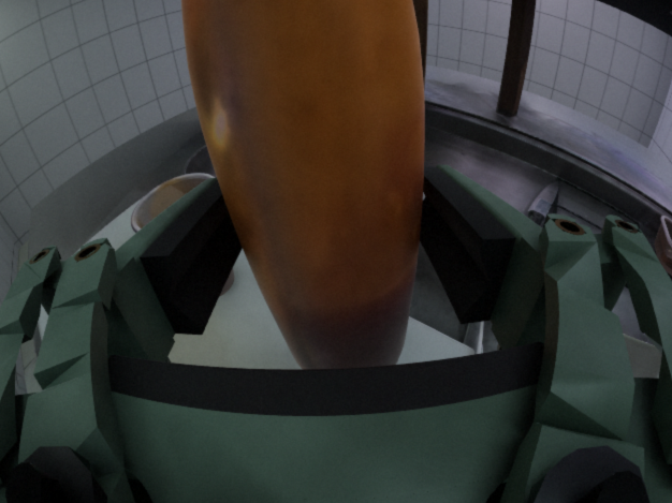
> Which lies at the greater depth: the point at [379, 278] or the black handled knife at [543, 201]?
the black handled knife at [543, 201]
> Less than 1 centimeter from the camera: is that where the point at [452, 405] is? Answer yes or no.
no
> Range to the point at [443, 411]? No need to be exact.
2 centimeters
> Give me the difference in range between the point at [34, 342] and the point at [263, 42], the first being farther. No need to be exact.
19 centimeters
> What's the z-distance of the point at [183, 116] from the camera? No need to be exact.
76 centimeters
